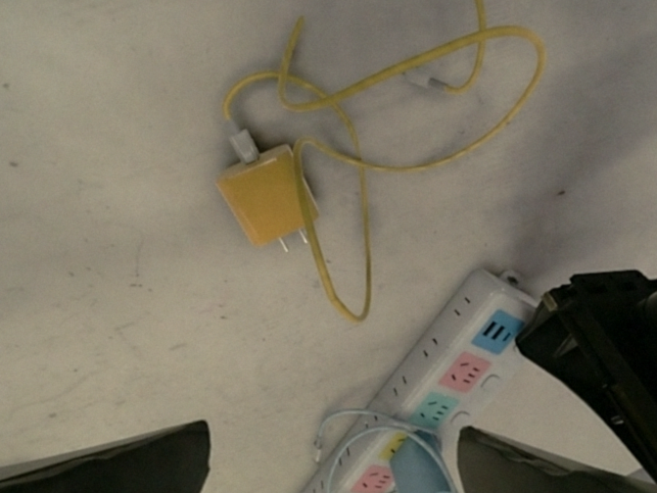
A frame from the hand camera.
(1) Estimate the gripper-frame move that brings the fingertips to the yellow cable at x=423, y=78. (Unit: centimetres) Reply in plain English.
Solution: Using the gripper's own axes, the move from the fingertips to the yellow cable at x=423, y=78 is 4.3 centimetres to the right, 9.3 centimetres up and 12.0 centimetres forward.
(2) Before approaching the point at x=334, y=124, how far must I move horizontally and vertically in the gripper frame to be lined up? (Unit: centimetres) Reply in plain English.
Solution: The alignment correction needed for the point at x=334, y=124 in the end effector's frame is 0.7 centimetres to the left and 6.9 centimetres up.
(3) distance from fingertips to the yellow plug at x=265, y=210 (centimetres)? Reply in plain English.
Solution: The yellow plug at x=265, y=210 lies roughly 11.1 centimetres from the fingertips.
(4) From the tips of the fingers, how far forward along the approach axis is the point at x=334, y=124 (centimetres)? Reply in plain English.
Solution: The gripper's remaining advance to be level with the point at x=334, y=124 is 13.1 centimetres.
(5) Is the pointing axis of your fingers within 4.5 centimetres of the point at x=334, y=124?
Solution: No
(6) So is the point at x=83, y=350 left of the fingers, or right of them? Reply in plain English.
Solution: The lateral correction needed for the point at x=83, y=350 is to the left.
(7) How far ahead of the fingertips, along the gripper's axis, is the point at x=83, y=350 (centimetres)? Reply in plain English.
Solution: To be level with the point at x=83, y=350, the gripper must still advance 11.0 centimetres.
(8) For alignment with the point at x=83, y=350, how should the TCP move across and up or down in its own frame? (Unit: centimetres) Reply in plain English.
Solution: To center the point at x=83, y=350 on the tool axis, the gripper moves 16.8 centimetres to the left and 7.2 centimetres down.
